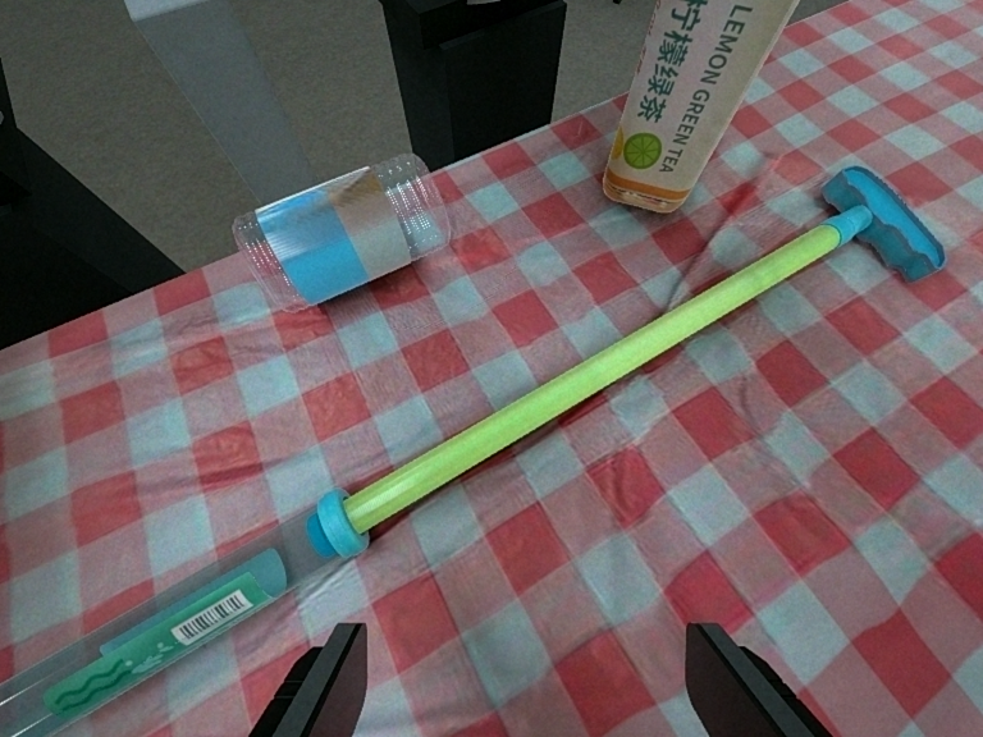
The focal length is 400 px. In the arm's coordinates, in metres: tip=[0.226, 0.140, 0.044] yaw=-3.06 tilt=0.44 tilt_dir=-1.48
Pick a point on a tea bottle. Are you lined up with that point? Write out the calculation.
Tea bottle: at (690, 108)
Spot straight below the gripper: (511, 596)
Error right in the image ≈ 0.097 m
Error up in the image ≈ 0.239 m
Image right, in the arm's axes = (cos(yaw), sin(yaw)) = (cos(-3.06), sin(-3.06)) = (-0.997, -0.082)
Image up, in the arm's axes = (-sin(yaw), cos(yaw)) = (0.082, -0.997)
Move = error right · image right + error up · image up = 0.097 · (-0.997, -0.082) + 0.239 · (0.082, -0.997) = (-0.077, -0.246) m
New position = tip + move = (0.226, 0.140) + (-0.077, -0.246) = (0.149, -0.106) m
Distance to move = √((-0.077)² + (-0.246)²) = 0.258 m
Lined up (within 0.02 m)? 0.258 ≥ 0.02, so no
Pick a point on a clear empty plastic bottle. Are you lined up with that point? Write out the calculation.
Clear empty plastic bottle: at (311, 265)
Spot straight below the gripper: (511, 596)
Error right in the image ≈ -0.106 m
Error up in the image ≈ 0.160 m
Image right, in the arm's axes = (cos(yaw), sin(yaw)) = (cos(-3.06), sin(-3.06)) = (-0.997, -0.082)
Image up, in the arm's axes = (-sin(yaw), cos(yaw)) = (0.082, -0.997)
Move = error right · image right + error up · image up = -0.106 · (-0.997, -0.082) + 0.160 · (0.082, -0.997) = (0.119, -0.151) m
New position = tip + move = (0.226, 0.140) + (0.119, -0.151) = (0.345, -0.011) m
Distance to move = √(0.119² + (-0.151)²) = 0.192 m
Lined up (within 0.02 m)? 0.192 ≥ 0.02, so no
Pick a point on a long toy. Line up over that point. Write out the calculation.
Long toy: at (187, 628)
Spot straight below the gripper: (511, 596)
Error right in the image ≈ -0.134 m
Error up in the image ≈ -0.008 m
Image right, in the arm's axes = (cos(yaw), sin(yaw)) = (cos(-3.06), sin(-3.06)) = (-0.997, -0.082)
Image up, in the arm's axes = (-sin(yaw), cos(yaw)) = (0.082, -0.997)
Move = error right · image right + error up · image up = -0.134 · (-0.997, -0.082) + (-0.008) · (0.082, -0.997) = (0.133, 0.019) m
New position = tip + move = (0.226, 0.140) + (0.133, 0.019) = (0.359, 0.159) m
Distance to move = √(0.133² + 0.019²) = 0.134 m
Already lined up (within 0.02 m)? 0.134 ≥ 0.02, so no
